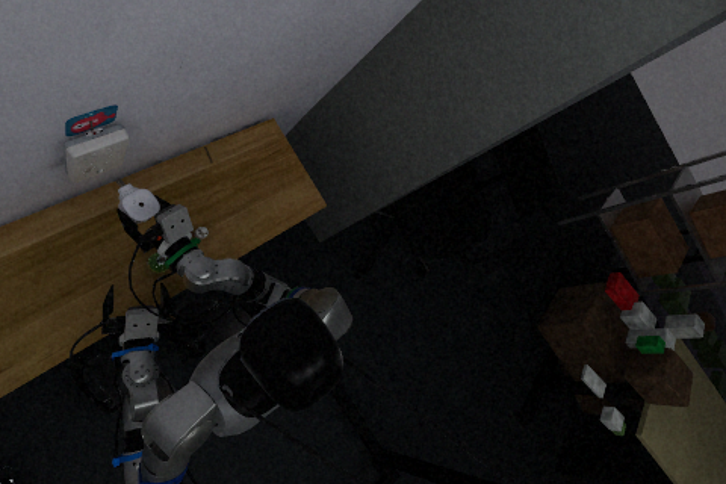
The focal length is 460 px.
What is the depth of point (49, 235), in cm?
94.9
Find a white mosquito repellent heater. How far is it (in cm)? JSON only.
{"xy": [130, 194], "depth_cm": 81.7}
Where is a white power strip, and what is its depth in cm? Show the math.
Pixel: (108, 155)
Edge pixels: (65, 164), (128, 139)
Apparent span = sqrt((128 - 65)^2 + (164 - 139)^2) = 68 px
Actual span: about 10.6 cm
Distance from the camera = focal length * actual span / apparent span = 460 * 10.6 / 68 = 71.7 cm
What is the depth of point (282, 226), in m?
1.25
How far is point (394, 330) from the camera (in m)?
2.15
